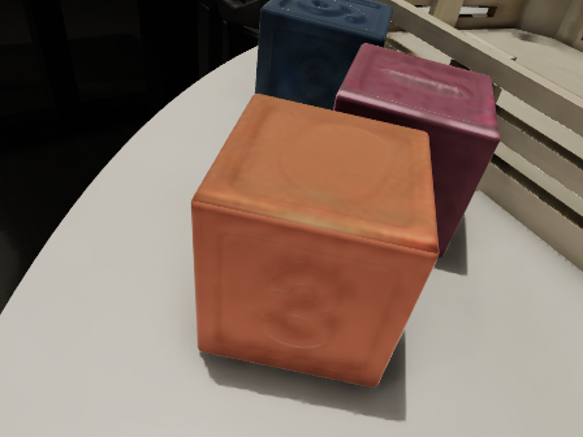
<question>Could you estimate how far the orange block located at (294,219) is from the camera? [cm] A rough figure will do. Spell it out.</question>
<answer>Nine centimetres.</answer>
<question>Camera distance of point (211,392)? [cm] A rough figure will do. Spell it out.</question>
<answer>Twelve centimetres.</answer>
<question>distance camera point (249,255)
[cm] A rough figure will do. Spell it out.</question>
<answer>Ten centimetres.</answer>
